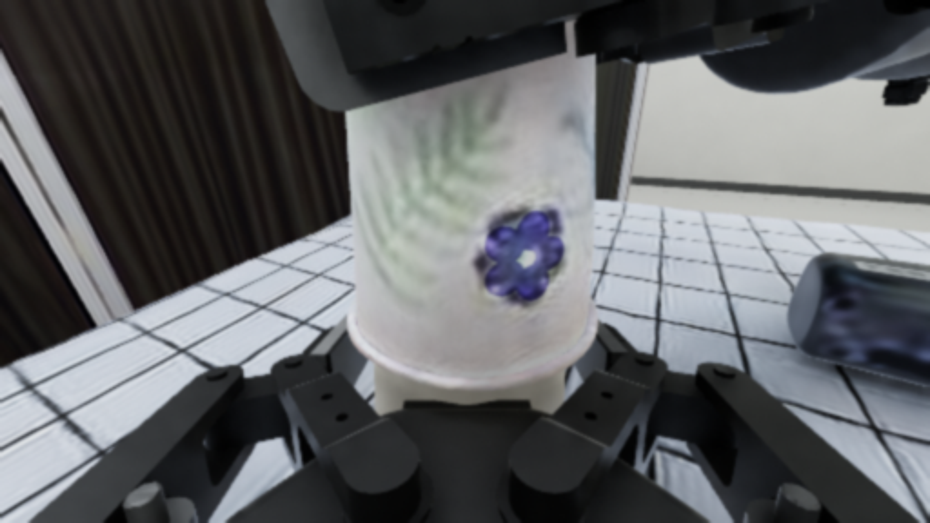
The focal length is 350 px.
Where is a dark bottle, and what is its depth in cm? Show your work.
Location: (867, 316)
Edge pixels: (855, 368), (870, 257)
Span in pixels = √((870 − 855)² + (368 − 257)²) = 112 px
True span ≈ 5.0 cm
Depth = focal length × true span / span in pixels = 350 × 5.0 / 112 = 15.6 cm
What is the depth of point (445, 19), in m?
0.040
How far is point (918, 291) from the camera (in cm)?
13.8
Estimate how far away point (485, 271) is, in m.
0.068
